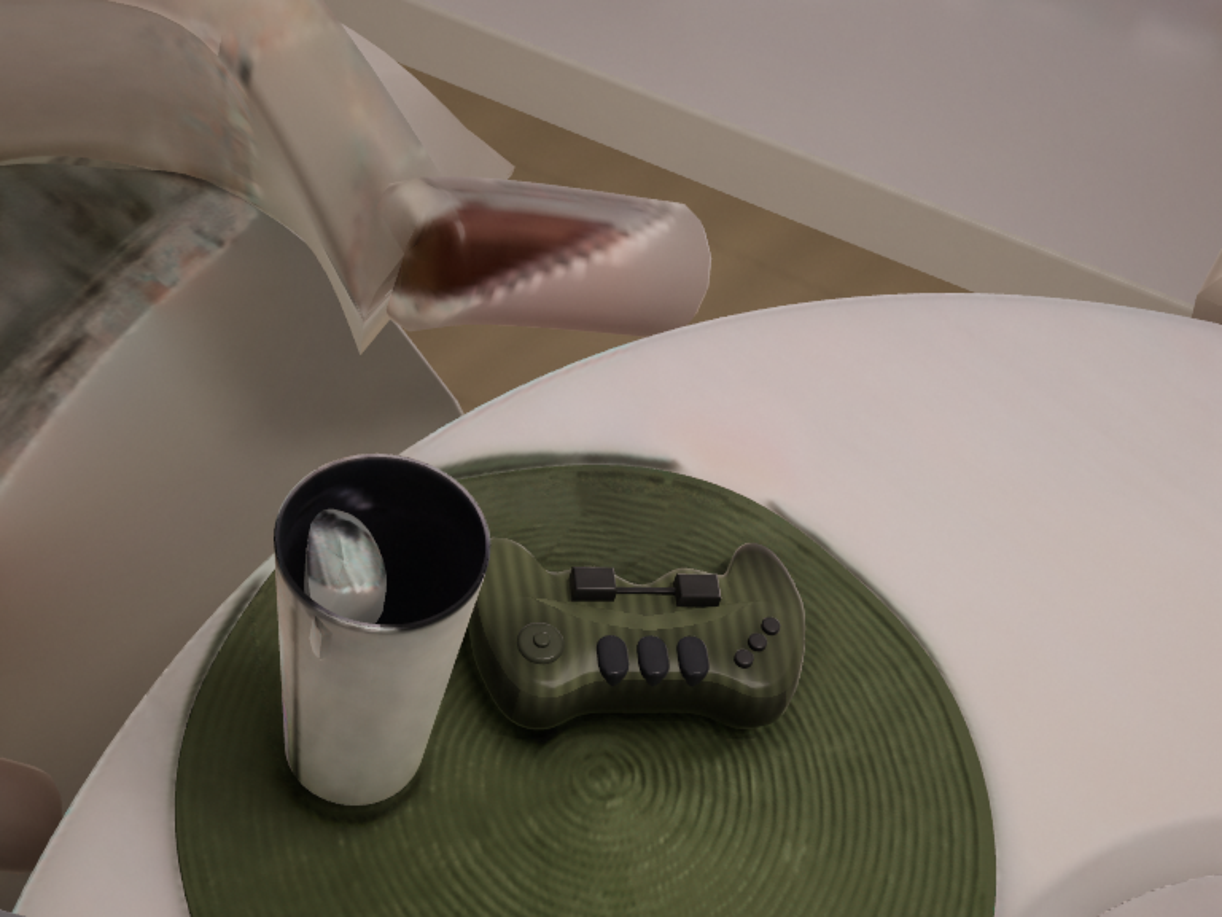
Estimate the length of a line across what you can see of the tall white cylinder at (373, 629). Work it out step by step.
Actual size ≈ 7.4 cm
Edge pixels: (278, 629), (466, 629)
Size in pixels = 466 - 278 = 188 px
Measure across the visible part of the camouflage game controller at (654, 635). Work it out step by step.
Actual size ≈ 15.8 cm
Edge pixels: (469, 632), (804, 639)
Size in pixels = sqrt((804 - 469)^2 + (639 - 632)^2) = 335 px
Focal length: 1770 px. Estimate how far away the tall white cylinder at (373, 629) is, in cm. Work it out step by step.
Depth = focal length * actual size / size in pixels = 1770 * 7.4 / 188 = 69.7 cm
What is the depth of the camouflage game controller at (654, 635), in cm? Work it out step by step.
Depth = focal length * actual size / size in pixels = 1770 * 15.8 / 335 = 83.5 cm
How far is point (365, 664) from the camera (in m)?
0.676
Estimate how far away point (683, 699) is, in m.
0.825
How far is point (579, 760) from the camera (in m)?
0.819
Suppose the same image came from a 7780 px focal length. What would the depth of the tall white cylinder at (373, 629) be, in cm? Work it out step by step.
Depth = focal length * actual size / size in pixels = 7780 * 7.4 / 188 = 306.2 cm
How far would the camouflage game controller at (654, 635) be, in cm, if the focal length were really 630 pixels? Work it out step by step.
Depth = focal length * actual size / size in pixels = 630 * 15.8 / 335 = 29.7 cm
